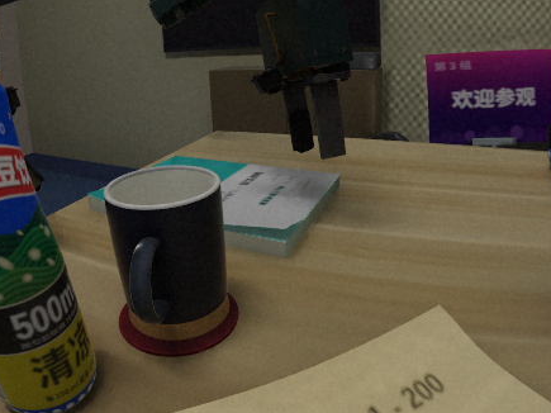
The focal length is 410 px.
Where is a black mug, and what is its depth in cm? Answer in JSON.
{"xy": [174, 229], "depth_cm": 23.2}
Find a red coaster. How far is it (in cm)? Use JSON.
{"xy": [156, 346], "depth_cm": 24.9}
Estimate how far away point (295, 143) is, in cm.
45.5
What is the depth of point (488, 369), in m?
0.161
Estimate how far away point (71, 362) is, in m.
0.188
